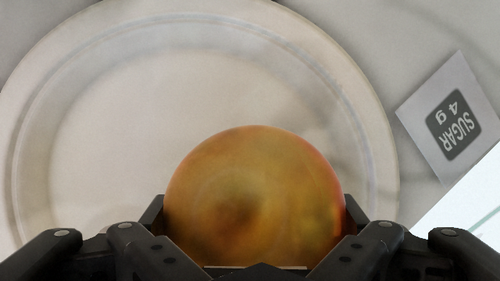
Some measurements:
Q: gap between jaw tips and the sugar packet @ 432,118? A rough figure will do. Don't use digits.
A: four inches
